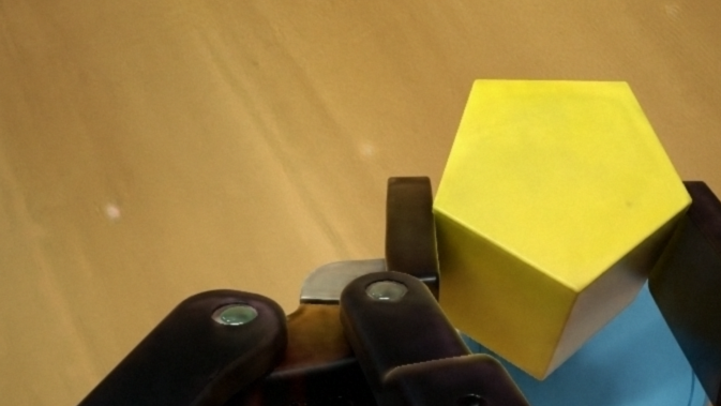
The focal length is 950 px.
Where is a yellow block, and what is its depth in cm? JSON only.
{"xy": [559, 240], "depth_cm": 14.2}
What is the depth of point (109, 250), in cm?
31.4
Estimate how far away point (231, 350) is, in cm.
10.6
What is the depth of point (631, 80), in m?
0.347
